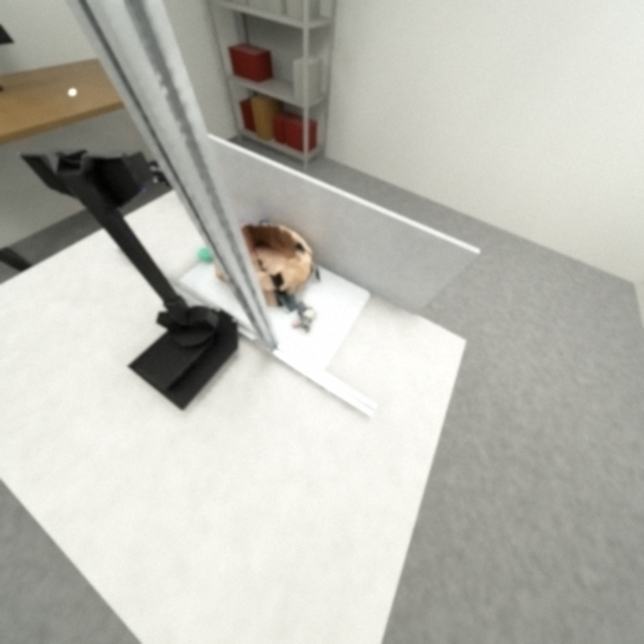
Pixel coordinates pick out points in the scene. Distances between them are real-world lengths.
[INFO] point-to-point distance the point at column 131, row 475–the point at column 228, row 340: 13 inches
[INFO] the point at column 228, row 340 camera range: 19 inches
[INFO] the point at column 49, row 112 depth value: 40 inches
